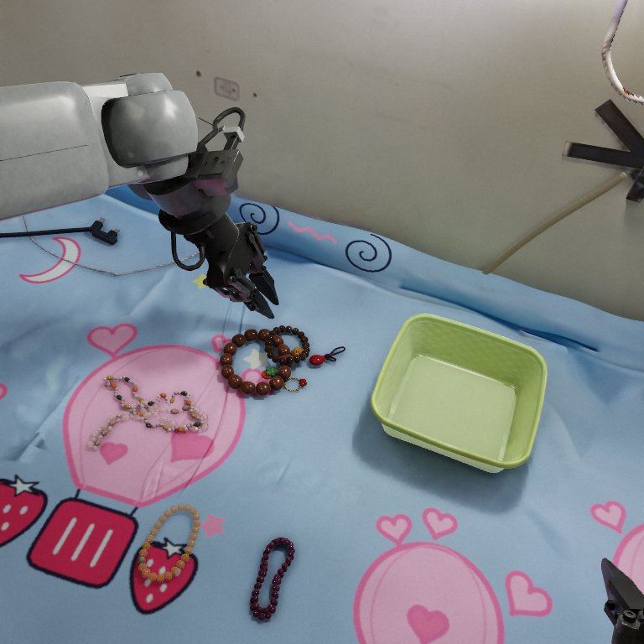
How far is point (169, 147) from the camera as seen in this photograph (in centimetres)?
59.3

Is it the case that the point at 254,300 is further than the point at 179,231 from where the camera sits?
Yes

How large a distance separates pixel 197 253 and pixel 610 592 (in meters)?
0.724

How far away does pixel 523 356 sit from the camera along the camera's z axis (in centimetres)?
81.2

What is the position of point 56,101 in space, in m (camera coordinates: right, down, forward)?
(-0.210, -0.174, 0.517)

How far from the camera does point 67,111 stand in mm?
524

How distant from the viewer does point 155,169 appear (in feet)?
1.987

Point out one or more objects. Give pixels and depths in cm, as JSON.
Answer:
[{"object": "brown wooden bead bracelet", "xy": [283, 371], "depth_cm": 80.2}, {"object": "multicolour bead necklace", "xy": [195, 424], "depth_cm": 75.7}, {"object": "green plastic basket", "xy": [451, 379], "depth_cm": 83.0}, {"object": "dark brown bead bracelet", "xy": [272, 332], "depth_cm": 84.4}, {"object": "dark purple bead bracelet", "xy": [289, 543], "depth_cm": 66.4}]

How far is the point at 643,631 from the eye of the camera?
0.324 metres

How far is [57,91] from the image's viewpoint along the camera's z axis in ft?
1.701

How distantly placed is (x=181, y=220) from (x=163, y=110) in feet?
0.423

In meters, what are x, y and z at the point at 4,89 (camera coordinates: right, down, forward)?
(-0.238, -0.175, 0.492)

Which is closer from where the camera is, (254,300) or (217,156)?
(217,156)

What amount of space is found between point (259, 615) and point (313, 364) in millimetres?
310

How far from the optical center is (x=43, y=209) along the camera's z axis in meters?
0.522

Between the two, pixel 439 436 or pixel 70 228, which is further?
pixel 70 228

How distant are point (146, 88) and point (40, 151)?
0.407 feet

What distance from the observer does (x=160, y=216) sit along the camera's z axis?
0.709m
